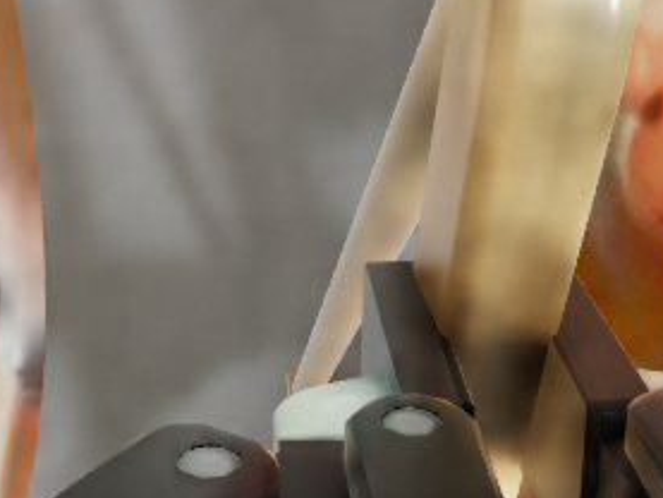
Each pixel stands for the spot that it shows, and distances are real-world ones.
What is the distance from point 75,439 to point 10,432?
22.7cm

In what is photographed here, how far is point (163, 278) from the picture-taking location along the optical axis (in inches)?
23.60

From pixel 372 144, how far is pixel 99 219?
0.119 m

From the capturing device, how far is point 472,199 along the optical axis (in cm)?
13.6

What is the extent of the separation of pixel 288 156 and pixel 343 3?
72 millimetres

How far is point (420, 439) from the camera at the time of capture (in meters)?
0.125

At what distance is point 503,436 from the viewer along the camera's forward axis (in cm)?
16.3

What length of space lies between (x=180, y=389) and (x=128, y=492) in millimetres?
477

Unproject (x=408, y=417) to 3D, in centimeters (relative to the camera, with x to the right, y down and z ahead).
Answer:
(0.7, 1.5, 12.8)

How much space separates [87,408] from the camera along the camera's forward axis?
58.7 cm

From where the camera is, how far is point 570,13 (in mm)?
122

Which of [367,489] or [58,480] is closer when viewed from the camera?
[367,489]

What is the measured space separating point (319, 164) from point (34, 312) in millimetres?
257

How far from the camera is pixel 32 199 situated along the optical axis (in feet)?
1.233

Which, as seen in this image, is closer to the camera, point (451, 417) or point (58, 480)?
point (451, 417)

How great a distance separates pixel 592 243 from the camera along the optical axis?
0.829 ft

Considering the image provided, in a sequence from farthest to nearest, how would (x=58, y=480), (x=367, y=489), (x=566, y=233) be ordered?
(x=58, y=480) > (x=566, y=233) > (x=367, y=489)

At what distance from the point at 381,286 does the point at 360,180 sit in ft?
1.474

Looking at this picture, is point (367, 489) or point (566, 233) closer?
point (367, 489)

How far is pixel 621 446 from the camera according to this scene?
13.7 cm

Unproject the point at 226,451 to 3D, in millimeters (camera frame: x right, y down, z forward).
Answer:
(-9, 17, 123)

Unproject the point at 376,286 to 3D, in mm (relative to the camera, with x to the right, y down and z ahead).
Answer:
(5, 4, 162)

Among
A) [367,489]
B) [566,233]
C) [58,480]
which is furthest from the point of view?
[58,480]
